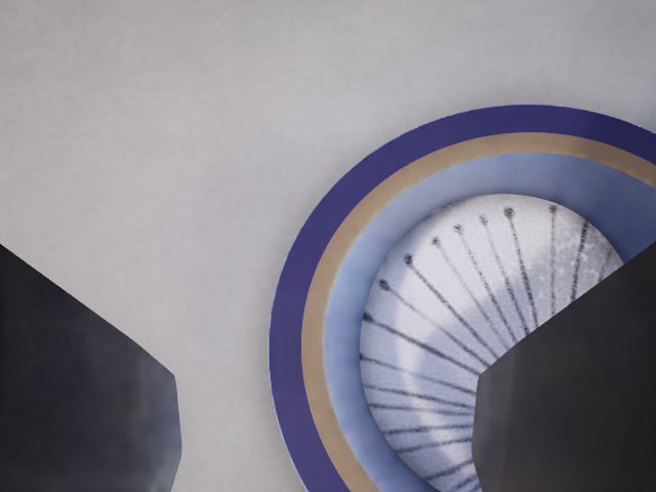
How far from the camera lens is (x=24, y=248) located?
164 millimetres

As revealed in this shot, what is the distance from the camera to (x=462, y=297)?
0.501 feet

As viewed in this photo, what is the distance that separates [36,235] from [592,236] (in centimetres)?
12.9

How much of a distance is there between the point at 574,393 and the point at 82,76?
156 millimetres

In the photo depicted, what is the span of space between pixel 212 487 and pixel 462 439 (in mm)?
55

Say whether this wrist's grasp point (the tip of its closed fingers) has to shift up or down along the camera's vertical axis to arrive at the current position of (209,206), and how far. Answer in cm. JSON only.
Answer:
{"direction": "up", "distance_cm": 3.0}

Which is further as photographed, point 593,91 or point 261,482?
point 593,91

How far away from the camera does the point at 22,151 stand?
17.0 centimetres

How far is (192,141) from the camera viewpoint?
171 millimetres

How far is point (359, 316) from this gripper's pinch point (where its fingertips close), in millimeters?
64

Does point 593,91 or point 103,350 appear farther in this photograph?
point 593,91

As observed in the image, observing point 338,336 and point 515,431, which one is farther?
point 338,336

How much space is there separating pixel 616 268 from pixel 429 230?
0.138 feet

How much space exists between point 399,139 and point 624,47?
0.08 m

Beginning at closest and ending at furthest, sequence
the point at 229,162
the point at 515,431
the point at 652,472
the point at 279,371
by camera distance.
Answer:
the point at 652,472
the point at 515,431
the point at 279,371
the point at 229,162

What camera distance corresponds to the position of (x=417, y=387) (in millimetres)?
148

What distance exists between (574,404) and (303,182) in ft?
0.40

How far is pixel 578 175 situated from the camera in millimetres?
143

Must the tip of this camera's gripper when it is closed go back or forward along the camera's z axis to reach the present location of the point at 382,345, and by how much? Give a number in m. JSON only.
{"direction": "forward", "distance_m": 0.064}

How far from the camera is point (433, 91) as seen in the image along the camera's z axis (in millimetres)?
174

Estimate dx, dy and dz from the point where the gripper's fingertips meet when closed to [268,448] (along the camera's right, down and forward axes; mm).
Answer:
(-13, 24, 66)

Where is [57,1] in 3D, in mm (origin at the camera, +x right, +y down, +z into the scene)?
(-70, -64, 181)

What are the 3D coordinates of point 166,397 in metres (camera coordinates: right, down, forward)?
(-0.018, 0.017, 0.079)

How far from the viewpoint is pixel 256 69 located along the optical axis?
0.577 feet

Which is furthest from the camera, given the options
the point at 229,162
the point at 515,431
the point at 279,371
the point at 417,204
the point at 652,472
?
the point at 229,162

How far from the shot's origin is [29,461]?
0.05m

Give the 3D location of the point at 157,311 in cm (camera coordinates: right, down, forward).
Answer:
(-3.9, 1.5, 16.0)
